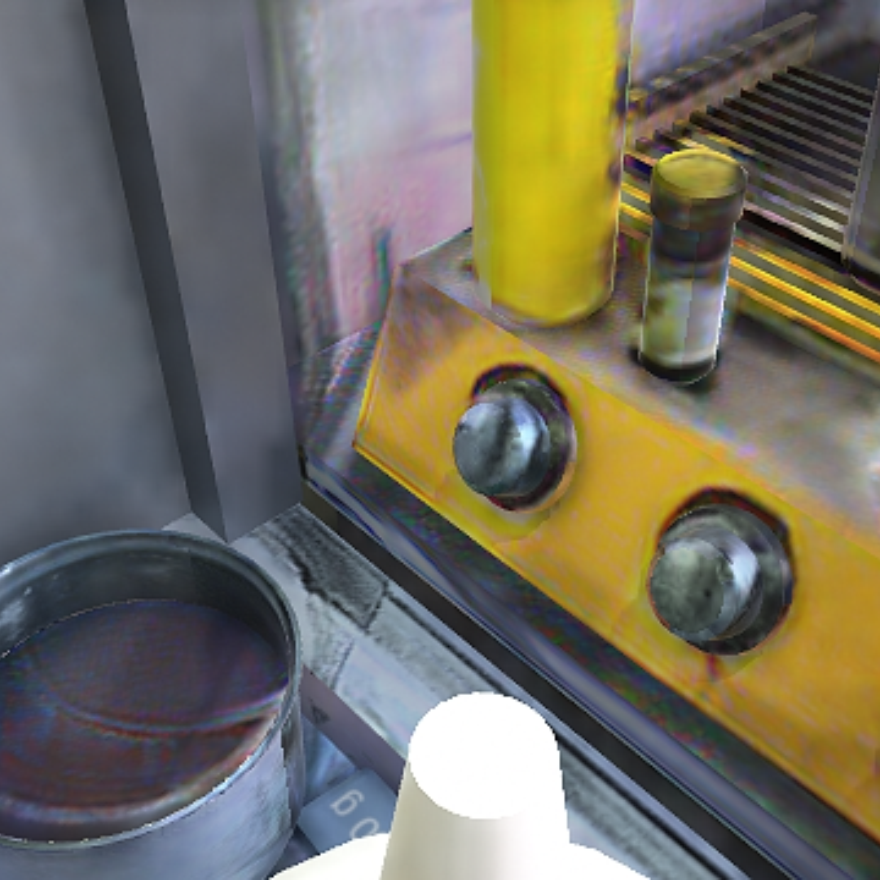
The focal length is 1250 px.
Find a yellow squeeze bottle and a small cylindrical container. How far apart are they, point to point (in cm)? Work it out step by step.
Yellow squeeze bottle: at (568, 162), depth ≈ 49.7 cm
Small cylindrical container: at (707, 218), depth ≈ 46.4 cm
Offset in the image plane ≈ 5.7 cm
Depth offset = 49.7 − 46.4 = 3.3 cm
Distance = √(offset in the image plane² + depth offset²) = √(5.7² + 3.3²) = 6.6 cm
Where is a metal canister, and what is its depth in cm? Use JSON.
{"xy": [160, 739], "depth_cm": 55.8}
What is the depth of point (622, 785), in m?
0.55
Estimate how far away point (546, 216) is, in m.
0.51
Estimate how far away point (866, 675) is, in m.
0.46
